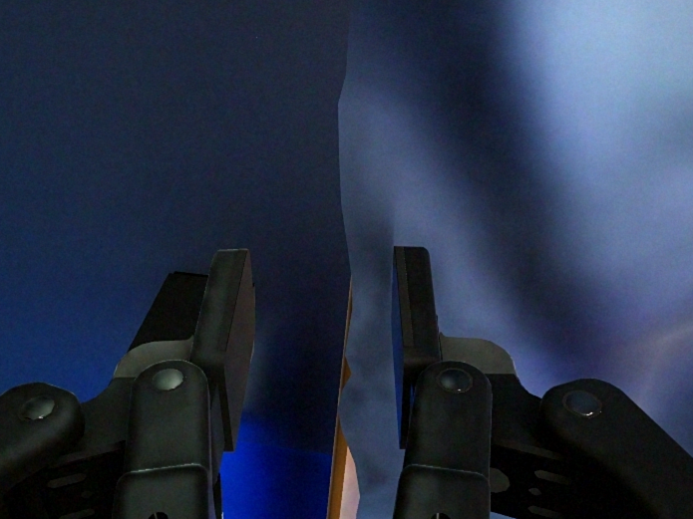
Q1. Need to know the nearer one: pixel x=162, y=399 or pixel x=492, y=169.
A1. Pixel x=162, y=399 is the nearer one.

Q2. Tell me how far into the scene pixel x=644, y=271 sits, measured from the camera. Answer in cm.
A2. Around 16.2 centimetres.

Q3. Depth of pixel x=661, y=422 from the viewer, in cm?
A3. Its depth is about 18.9 centimetres.

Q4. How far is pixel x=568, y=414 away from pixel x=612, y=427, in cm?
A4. I get 0.6 centimetres.

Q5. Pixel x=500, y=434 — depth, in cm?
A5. Somewhere near 11.8 centimetres.

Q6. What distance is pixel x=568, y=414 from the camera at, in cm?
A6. About 11.4 centimetres from the camera.

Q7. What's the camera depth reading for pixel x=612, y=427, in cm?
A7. It's about 11.2 centimetres away.

